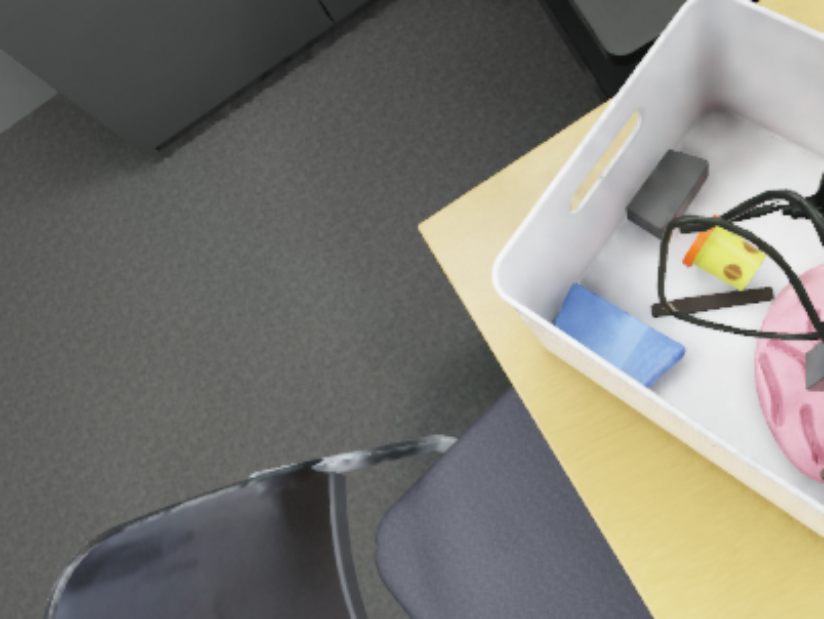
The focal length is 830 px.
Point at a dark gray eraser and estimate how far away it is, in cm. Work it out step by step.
Position in the image: (669, 199)
Edge pixels: (641, 229), (694, 155)
Size in pixels = √((694 − 641)² + (229 − 155)²) = 91 px
True size ≈ 7.8 cm
Depth = focal length × true size ÷ size in pixels = 830 × 7.8 ÷ 91 = 71.1 cm
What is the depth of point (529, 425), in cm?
99.3
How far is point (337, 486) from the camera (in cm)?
89.2
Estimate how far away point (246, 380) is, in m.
1.97
